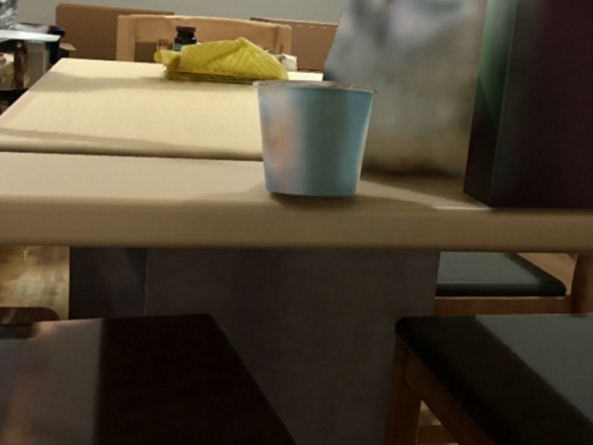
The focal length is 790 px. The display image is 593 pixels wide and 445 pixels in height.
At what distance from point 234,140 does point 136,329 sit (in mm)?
374

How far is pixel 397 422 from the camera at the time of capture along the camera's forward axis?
1211mm

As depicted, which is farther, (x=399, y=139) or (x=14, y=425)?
(x=14, y=425)

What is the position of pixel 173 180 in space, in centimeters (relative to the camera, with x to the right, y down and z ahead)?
(-9.7, -3.3, 61.9)

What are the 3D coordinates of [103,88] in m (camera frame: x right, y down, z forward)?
(-0.294, -0.204, 1.190)

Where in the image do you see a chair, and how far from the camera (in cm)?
(526,396), 96.4 cm

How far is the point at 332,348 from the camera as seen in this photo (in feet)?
4.186

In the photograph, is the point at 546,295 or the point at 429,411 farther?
the point at 429,411

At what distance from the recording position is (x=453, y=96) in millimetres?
689

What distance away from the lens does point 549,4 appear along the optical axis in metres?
0.575

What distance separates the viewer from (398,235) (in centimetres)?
59.7

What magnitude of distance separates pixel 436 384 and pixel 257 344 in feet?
0.997

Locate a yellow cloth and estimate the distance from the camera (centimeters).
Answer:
(215, 66), 137.6 centimeters

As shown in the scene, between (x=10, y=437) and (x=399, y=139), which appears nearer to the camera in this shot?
(x=399, y=139)

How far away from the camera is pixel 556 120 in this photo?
1.974 ft

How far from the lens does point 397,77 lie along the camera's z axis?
0.682 meters

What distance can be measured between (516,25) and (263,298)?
73.8 cm

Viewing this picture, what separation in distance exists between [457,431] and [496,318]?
245mm

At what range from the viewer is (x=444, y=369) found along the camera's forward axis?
40.69 inches
